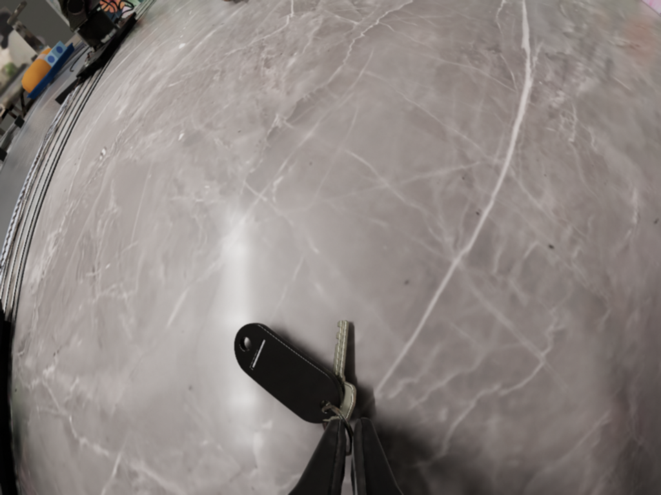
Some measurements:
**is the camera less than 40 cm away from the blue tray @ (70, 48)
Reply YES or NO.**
NO.

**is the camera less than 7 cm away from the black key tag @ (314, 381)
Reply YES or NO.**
NO.

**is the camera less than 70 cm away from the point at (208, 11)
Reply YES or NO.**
YES.

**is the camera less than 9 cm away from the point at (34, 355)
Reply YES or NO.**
NO.

